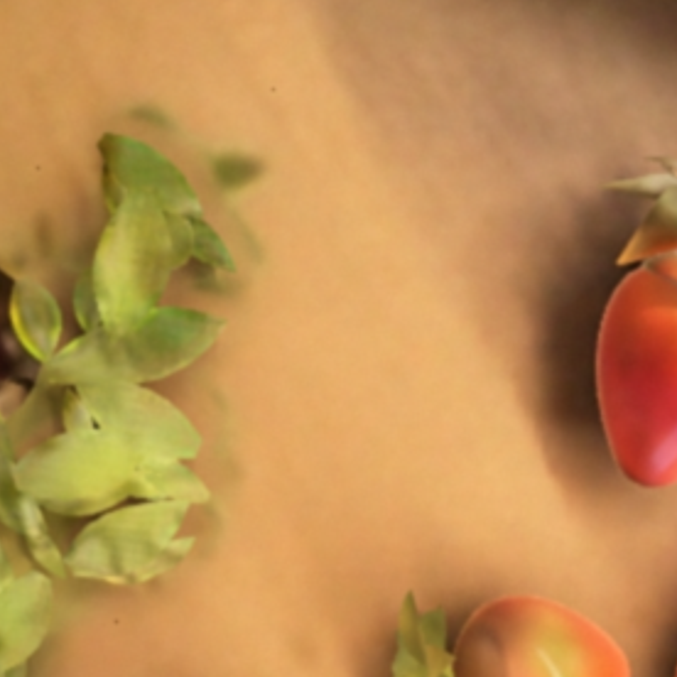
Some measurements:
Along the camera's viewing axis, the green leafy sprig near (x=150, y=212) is 8.7 cm out.
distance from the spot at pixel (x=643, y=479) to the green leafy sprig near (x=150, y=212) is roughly 6.7 cm
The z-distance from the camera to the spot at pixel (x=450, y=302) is 10.2 cm.
